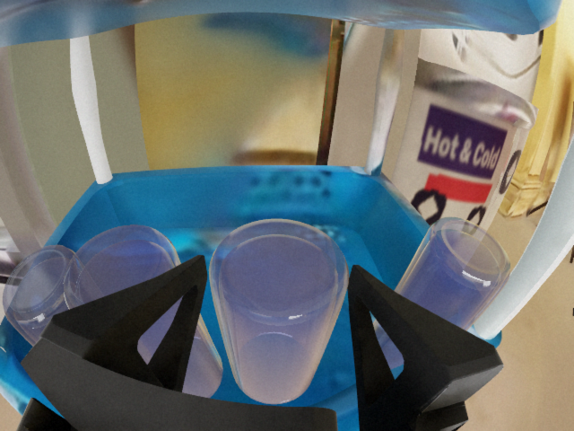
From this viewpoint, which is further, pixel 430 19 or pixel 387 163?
pixel 387 163

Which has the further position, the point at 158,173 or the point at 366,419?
the point at 158,173

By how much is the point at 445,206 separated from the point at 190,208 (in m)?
0.370

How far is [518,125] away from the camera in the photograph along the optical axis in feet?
0.819

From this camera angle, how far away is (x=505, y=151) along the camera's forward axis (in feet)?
0.906

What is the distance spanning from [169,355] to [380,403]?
81mm

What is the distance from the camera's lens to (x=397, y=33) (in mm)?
218

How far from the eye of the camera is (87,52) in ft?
0.603

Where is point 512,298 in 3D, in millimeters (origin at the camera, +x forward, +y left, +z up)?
(110, -146, -54)

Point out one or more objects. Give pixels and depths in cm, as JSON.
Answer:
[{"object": "transparent glass", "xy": [294, 269], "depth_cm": 10.2}]

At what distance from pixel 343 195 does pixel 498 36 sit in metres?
0.427

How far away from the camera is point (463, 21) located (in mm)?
95

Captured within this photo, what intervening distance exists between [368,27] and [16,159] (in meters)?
0.554

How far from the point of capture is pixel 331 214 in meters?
0.354

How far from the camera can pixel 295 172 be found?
323 millimetres

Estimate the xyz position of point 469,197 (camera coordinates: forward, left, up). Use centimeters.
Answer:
(31.8, -28.3, 2.7)

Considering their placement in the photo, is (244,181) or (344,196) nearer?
(244,181)

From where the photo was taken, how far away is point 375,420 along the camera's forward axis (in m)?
0.063
